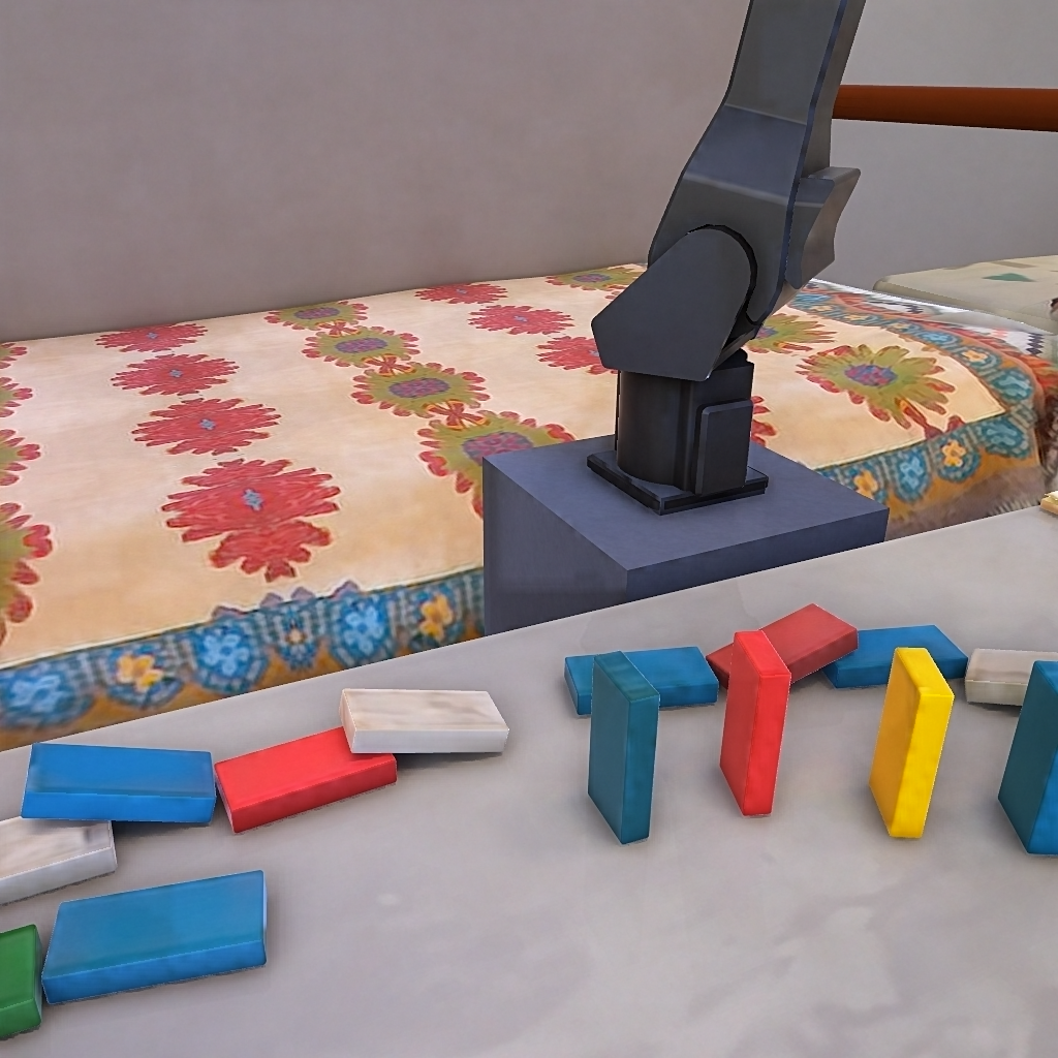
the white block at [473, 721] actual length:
5 centimetres
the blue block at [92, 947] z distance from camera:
20 centimetres
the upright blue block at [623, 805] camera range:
24 centimetres
